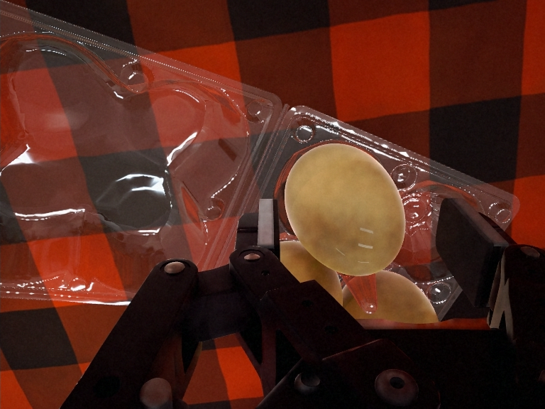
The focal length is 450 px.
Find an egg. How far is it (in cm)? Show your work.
Pixel: (324, 197)
Endpoints: (314, 147), (376, 272)
Span in the image = √((376 - 314)² + (272 - 147)²) = 140 px
Physical span ≈ 5.5 cm
Distance from the camera = focal length · physical span / span in the image = 450 · 5.5 / 140 = 17.7 cm
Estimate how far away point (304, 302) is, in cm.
9.5
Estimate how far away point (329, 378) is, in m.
0.077
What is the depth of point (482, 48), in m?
0.190
